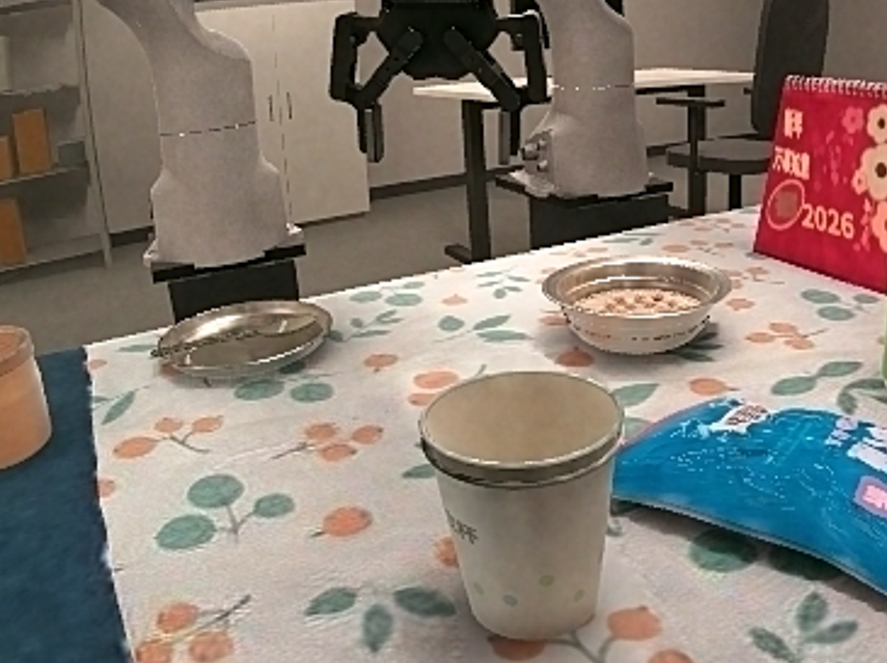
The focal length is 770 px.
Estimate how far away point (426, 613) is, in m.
0.282
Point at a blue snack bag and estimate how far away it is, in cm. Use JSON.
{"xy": [754, 462], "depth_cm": 33.2}
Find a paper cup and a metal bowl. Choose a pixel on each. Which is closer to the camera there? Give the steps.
Paper cup: at (496, 435), depth: about 30.3 cm
Metal bowl: at (574, 282), depth: about 58.6 cm
Compare the depths: 30.3 < 58.6
Closer: paper cup
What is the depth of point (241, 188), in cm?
76.7
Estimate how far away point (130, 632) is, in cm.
25.5
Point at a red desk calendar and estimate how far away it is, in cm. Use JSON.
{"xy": [815, 185], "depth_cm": 67.3}
